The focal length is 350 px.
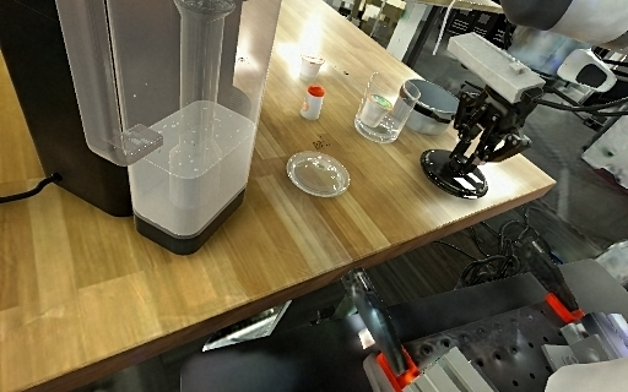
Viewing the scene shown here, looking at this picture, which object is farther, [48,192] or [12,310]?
[48,192]

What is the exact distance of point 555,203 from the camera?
211.4 centimetres

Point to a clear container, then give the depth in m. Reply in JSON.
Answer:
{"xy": [380, 96], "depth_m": 0.561}

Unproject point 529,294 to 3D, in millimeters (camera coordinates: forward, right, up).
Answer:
(439, 274, -126)

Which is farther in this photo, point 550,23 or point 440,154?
point 440,154

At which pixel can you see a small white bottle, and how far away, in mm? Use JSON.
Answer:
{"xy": [313, 112], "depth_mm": 602}

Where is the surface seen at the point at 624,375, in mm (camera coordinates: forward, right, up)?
(236, 213, -123)

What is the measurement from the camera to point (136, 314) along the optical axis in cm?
30.6

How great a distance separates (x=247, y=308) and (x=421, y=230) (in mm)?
265

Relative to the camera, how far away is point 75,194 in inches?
14.50

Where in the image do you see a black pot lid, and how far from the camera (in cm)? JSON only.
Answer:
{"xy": [434, 162], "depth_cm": 57.7}

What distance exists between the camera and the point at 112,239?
1.147 ft

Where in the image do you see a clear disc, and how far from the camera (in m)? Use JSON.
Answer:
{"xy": [331, 173], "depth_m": 0.496}

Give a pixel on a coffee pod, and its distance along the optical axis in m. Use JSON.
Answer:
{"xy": [308, 61], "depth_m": 0.679}

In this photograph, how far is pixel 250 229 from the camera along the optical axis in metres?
0.406

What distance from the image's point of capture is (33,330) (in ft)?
0.906

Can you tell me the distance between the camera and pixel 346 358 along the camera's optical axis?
1.047ft

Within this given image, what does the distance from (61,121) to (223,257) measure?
0.632ft

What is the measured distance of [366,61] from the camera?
885mm

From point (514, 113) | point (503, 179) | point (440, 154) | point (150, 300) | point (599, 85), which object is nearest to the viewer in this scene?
point (150, 300)

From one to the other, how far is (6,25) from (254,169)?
28.2 cm

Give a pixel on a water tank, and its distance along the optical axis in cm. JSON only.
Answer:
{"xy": [177, 157], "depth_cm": 26.7}

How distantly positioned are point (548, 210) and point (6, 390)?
241.3 centimetres
